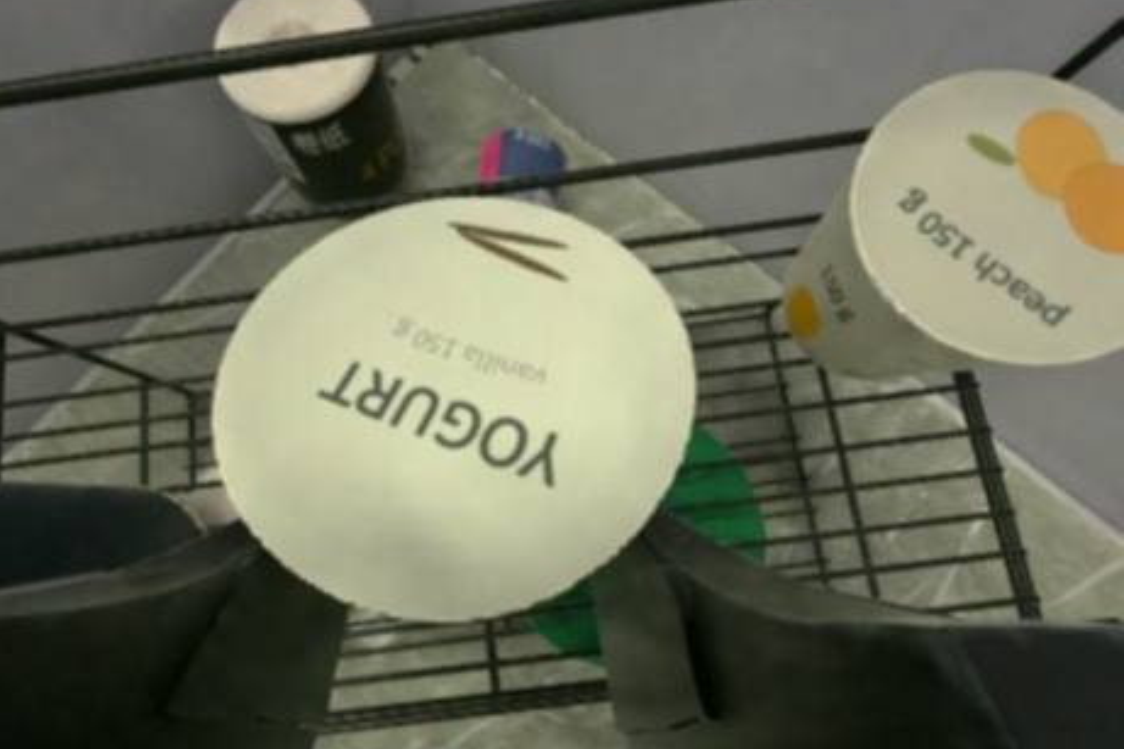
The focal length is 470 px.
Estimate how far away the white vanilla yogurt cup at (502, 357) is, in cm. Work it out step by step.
Physical span ≈ 9.3 cm
Edges: (290, 570), (619, 241)
Apparent span = √((619 - 290)² + (570 - 241)²) = 465 px
Distance = focal length · physical span / apparent span = 470 · 9.3 / 465 = 9.4 cm
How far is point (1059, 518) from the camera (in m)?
0.320
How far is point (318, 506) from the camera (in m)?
0.084
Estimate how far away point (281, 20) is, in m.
0.280
